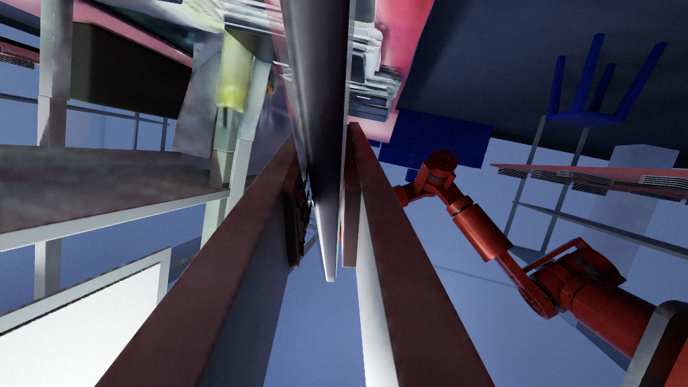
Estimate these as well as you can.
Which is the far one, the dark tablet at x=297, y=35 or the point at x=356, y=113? It would be the point at x=356, y=113.
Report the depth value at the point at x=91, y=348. Somewhere near 41.6 cm.
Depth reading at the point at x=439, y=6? 157.4 cm from the camera.
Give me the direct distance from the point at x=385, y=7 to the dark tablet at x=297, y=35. They're about 47.3 cm apart.
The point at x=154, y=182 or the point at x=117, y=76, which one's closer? The point at x=154, y=182 is closer.
